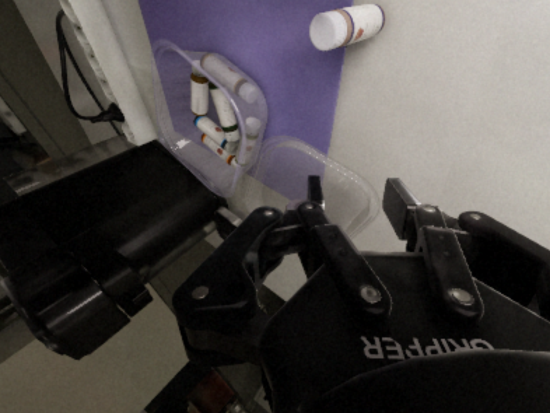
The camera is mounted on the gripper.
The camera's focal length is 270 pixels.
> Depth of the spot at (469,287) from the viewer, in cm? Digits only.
7.0
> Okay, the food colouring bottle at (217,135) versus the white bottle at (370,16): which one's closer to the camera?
white bottle
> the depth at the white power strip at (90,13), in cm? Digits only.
44.6
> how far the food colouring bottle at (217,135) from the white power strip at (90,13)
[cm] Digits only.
29.4
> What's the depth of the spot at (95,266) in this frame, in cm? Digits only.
41.9
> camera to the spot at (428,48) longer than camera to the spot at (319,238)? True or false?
True.
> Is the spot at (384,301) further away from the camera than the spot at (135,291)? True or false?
False.
